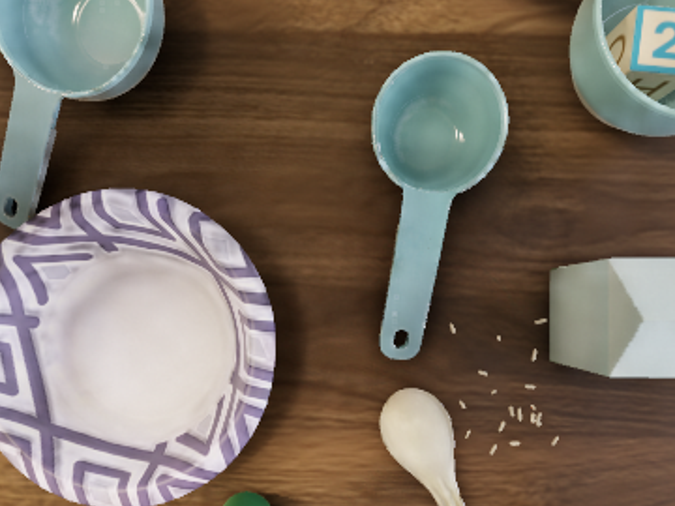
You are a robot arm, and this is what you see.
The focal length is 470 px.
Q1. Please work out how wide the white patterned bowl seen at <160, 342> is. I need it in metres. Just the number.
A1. 0.148

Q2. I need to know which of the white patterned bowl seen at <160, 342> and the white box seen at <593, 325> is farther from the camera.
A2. white patterned bowl

